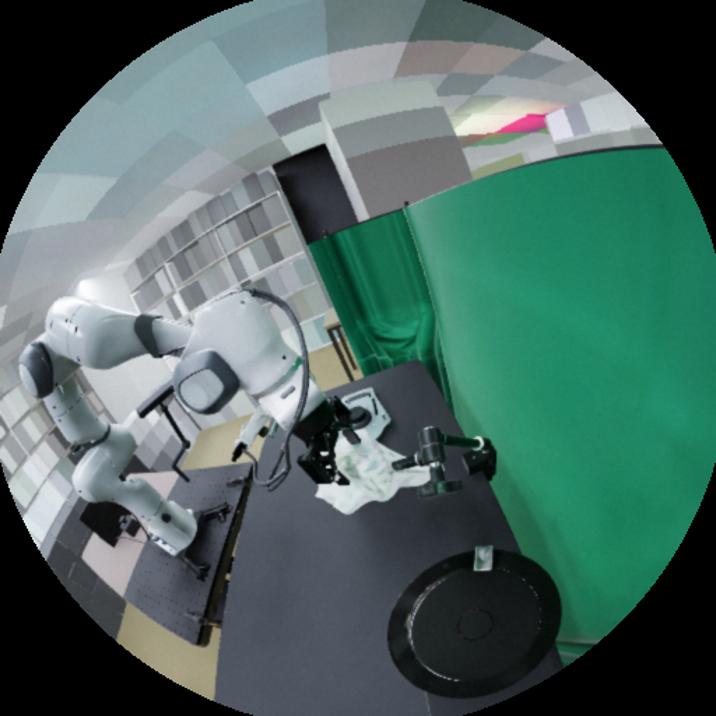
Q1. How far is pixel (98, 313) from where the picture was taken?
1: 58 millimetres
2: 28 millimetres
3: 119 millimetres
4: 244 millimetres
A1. 4

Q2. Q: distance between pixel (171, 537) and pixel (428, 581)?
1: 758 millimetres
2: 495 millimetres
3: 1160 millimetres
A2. 1

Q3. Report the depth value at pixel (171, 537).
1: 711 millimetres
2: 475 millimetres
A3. 2

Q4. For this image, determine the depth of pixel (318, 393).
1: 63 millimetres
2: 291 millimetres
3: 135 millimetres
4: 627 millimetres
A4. 2

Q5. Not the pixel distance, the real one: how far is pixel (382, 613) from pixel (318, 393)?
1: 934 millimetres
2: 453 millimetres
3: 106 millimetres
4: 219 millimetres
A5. 2

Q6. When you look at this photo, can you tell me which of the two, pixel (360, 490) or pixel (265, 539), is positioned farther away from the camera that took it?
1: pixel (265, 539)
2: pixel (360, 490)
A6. 1

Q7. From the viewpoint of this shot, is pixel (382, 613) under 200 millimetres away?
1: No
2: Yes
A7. 1

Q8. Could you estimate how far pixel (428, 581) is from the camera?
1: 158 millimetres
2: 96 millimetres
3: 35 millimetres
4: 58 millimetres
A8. 1

